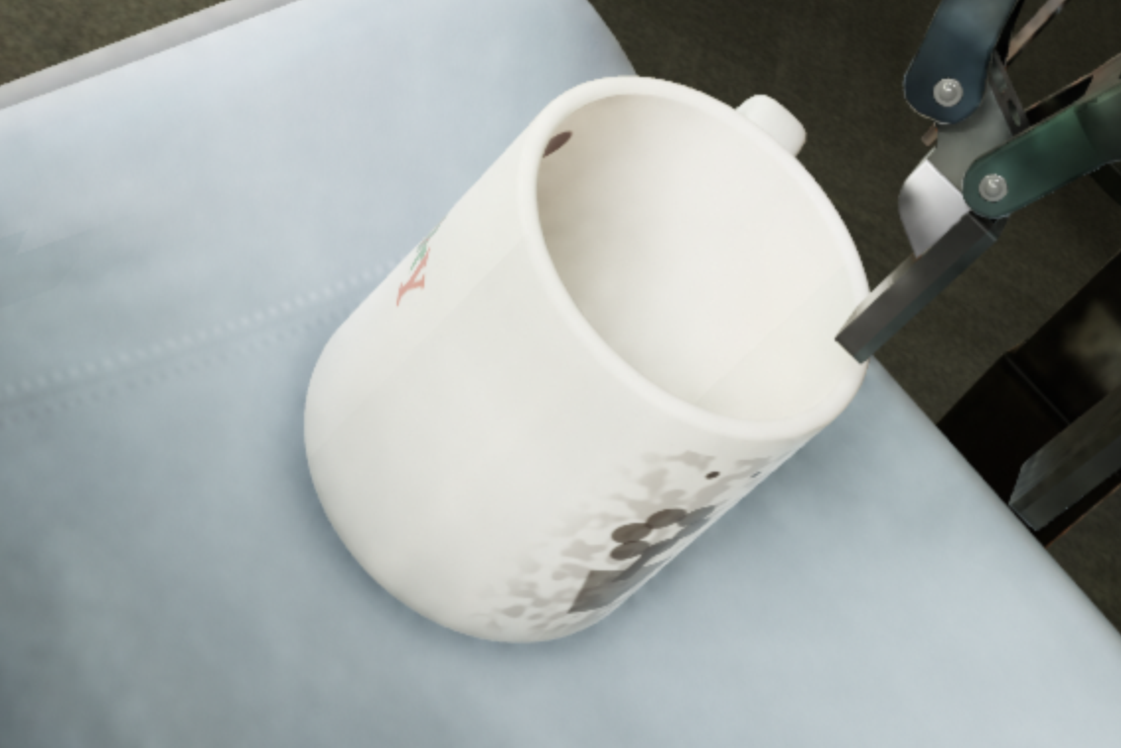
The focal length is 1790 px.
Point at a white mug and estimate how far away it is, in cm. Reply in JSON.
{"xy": [604, 368], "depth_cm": 34.3}
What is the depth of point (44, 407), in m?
0.394
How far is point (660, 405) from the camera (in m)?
0.345
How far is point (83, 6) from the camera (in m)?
1.388
